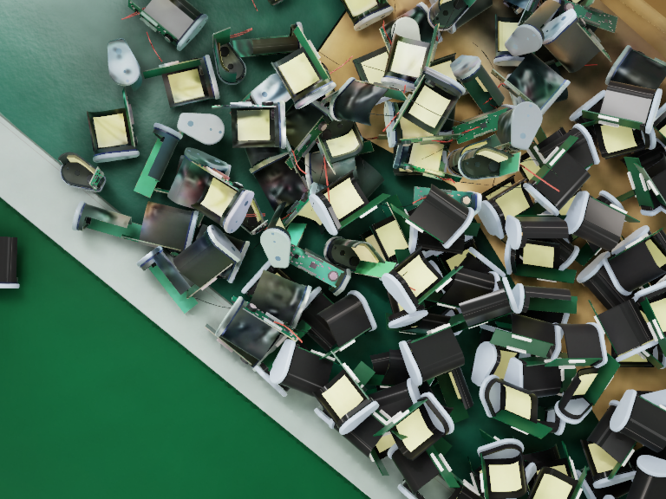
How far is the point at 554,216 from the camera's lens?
0.787 metres

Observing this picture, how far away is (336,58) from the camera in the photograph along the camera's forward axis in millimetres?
812

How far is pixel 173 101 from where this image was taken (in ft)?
2.619

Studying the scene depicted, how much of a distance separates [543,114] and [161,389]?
389mm

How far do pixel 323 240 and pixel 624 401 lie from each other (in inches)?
10.68

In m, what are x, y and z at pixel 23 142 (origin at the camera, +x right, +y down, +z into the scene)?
(-0.245, -0.085, 0.786)

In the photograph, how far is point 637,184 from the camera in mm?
803

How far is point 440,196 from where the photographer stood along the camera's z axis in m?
0.739

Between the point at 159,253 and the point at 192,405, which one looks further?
the point at 192,405

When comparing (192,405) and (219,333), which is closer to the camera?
(219,333)

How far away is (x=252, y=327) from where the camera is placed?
760mm

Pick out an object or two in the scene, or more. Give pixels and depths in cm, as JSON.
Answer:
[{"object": "electronic component", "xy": [126, 61], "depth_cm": 75.6}]

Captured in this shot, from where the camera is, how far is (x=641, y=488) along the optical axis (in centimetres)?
77.5

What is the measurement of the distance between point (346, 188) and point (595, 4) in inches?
10.75

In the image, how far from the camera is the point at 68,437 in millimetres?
800

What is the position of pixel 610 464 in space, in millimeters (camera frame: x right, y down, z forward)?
(226, 176, 814)

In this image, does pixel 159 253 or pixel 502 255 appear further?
pixel 502 255

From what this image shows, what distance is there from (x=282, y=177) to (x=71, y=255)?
0.179 meters
